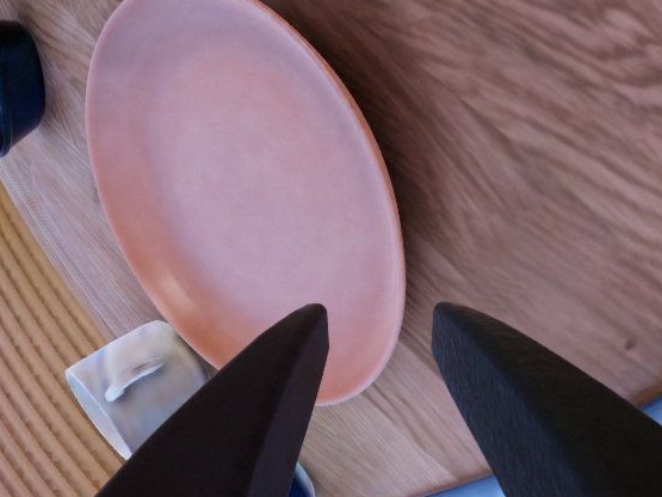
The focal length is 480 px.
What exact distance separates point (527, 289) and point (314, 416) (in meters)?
0.17

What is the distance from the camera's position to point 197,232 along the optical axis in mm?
248

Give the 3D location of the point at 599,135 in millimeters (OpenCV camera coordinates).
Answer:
(73, -31, 114)

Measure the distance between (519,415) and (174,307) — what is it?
234 mm

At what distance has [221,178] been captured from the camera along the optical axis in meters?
0.21

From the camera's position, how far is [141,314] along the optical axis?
1.219 feet

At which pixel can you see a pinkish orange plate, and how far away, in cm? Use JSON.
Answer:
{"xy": [210, 145], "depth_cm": 20.8}

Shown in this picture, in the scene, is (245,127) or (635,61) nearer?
(635,61)

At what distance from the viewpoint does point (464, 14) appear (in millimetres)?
121

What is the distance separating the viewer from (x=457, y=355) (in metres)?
0.09

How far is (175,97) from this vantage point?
209 mm

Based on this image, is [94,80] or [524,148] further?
[94,80]

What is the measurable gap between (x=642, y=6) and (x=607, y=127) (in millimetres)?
35

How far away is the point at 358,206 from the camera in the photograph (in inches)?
6.76

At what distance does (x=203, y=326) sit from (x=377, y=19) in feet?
0.62

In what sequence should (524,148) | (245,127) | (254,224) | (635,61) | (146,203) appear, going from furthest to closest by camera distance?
1. (146,203)
2. (254,224)
3. (245,127)
4. (524,148)
5. (635,61)

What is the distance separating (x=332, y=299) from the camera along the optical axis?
0.672 feet

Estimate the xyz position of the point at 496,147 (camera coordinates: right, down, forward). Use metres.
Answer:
(0.050, -0.030, 0.135)
